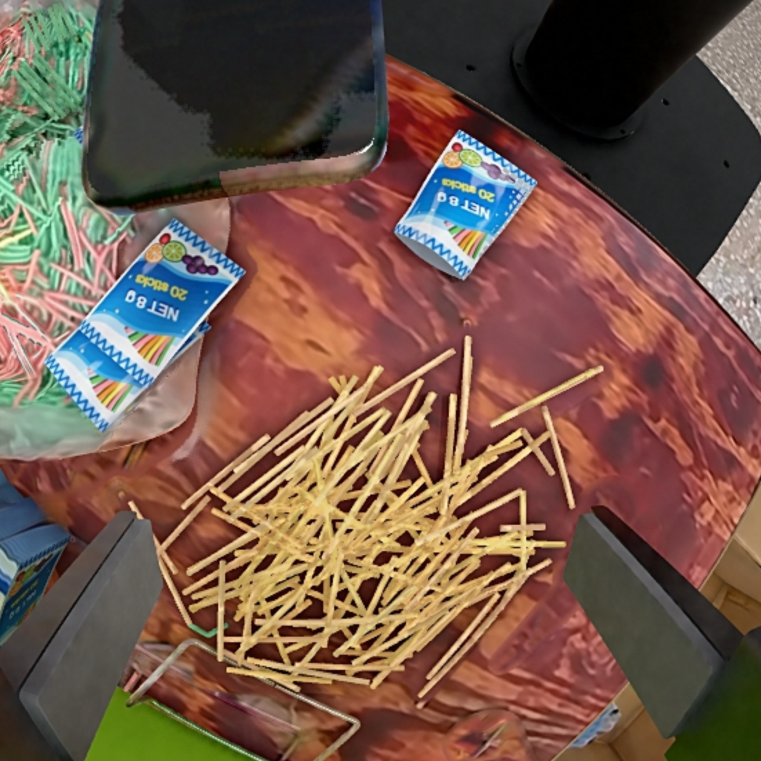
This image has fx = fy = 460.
the thin bent rod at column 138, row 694 sideways distance from gripper: 0.133 m to the left
end effector to the black phone axial: 0.018 m
the black phone vertical alignment error from the gripper's centerline, hand camera: 0.111 m up
